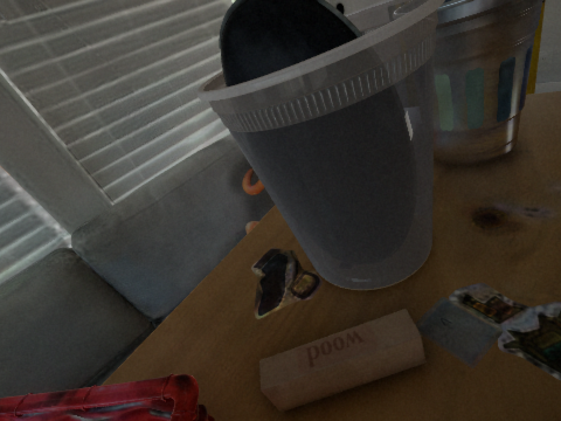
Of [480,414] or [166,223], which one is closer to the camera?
[480,414]

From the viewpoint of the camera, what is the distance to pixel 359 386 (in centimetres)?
14.1

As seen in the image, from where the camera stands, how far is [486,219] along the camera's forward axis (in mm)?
189

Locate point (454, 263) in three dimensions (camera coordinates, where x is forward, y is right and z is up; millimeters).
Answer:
(173, 106, -33)

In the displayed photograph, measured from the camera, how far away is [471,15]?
170 millimetres

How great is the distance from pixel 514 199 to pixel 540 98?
16.5 cm

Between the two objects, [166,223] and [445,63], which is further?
[166,223]

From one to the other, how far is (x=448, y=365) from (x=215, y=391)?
0.410ft

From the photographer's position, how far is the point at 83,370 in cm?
91.1

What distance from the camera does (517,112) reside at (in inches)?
8.28

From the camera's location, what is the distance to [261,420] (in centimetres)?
14.7

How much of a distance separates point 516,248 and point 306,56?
0.161 metres

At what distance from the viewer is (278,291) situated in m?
0.210

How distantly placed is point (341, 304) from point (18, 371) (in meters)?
1.046

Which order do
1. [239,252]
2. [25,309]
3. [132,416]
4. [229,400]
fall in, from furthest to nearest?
[25,309], [239,252], [229,400], [132,416]

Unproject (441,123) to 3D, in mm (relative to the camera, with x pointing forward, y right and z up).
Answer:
(229, 130, 70)

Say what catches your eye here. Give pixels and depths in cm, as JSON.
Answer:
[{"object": "clear plastic tub", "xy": [376, 146], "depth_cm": 11.8}, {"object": "wooden block", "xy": [388, 354], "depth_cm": 12.9}]

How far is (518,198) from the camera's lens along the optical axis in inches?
7.59
